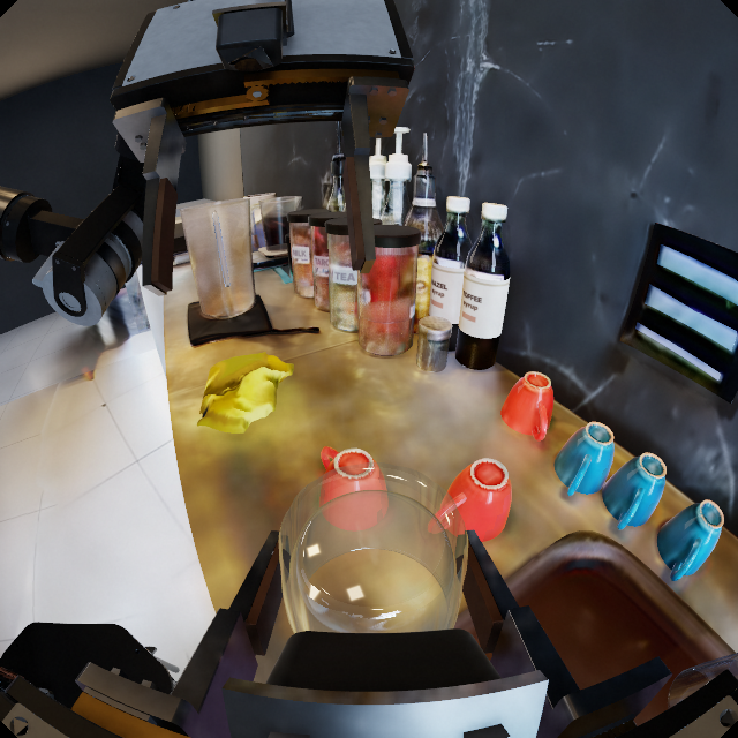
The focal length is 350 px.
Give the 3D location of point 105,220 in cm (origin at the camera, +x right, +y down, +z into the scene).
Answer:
(-25.4, -14.3, 25.0)

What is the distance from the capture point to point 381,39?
11.4 cm

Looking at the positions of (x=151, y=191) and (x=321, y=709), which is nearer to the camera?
(x=321, y=709)

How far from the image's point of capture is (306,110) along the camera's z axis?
0.446 feet

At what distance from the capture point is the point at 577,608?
0.20m

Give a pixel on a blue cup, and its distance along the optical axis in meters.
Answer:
(582,459), 0.294 meters

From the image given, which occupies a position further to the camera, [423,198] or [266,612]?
[423,198]

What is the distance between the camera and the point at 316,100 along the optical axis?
0.443 feet

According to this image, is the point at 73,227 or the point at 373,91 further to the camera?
the point at 73,227

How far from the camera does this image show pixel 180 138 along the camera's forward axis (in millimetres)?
127

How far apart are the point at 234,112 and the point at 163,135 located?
4.2 centimetres

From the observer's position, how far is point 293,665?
26 mm

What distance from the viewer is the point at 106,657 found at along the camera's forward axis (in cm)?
39.9

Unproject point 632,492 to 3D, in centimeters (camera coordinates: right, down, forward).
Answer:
(25.1, 11.8, 25.3)

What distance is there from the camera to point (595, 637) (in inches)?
6.85

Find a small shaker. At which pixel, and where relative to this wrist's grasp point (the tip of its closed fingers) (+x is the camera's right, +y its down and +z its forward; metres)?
(434, 362), offset (0.089, -0.077, 0.363)

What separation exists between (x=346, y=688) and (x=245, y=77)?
0.601ft

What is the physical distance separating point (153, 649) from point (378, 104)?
108.9cm

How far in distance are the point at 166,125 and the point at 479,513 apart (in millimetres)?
319

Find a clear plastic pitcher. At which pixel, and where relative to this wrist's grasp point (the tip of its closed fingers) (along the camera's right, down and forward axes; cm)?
[232, 263], offset (-25.0, -26.0, 46.8)
